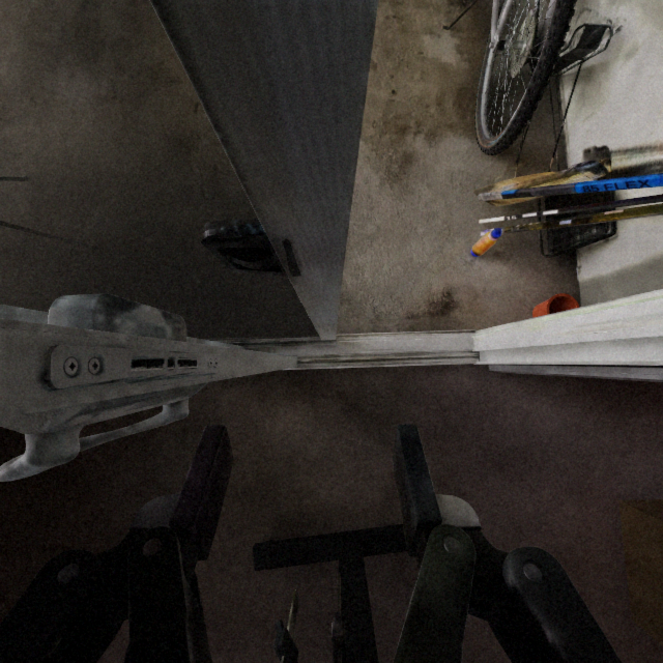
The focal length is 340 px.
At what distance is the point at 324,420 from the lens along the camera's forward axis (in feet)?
4.154

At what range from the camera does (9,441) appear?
4.160ft

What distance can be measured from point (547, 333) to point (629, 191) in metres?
0.725

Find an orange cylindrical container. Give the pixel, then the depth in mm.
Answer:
[490, 239], 1274 mm

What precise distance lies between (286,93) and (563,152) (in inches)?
71.61

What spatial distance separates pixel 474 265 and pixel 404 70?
3.015 feet

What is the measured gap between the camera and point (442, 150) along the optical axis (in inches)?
57.73

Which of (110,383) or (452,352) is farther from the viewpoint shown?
(452,352)

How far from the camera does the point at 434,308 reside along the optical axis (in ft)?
4.571

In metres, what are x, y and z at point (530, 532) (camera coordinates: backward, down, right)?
(-1.227, 0.721, 0.714)

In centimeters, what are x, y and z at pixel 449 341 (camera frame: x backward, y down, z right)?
(-126.3, 3.6, 43.3)

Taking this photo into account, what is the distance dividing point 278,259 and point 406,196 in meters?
1.342

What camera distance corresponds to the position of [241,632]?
120.6 cm

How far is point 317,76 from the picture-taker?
96mm

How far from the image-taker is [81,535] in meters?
1.238

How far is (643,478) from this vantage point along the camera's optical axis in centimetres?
124.0

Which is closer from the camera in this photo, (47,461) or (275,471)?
(47,461)

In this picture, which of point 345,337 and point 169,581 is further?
point 345,337
